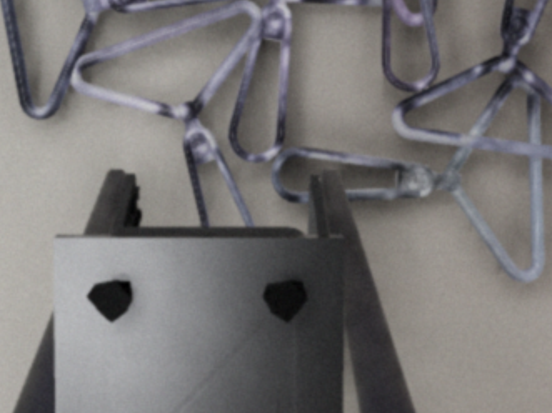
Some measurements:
Looking through the camera, the metal hook at (x=199, y=149) is about twenty-one centimetres away.
Given the spot at (x=110, y=185) and the spot at (x=341, y=114), the farther one from the lens is the spot at (x=341, y=114).
The real-world distance between the metal hook at (x=199, y=149) and the spot at (x=489, y=37) is approximately seven centimetres.
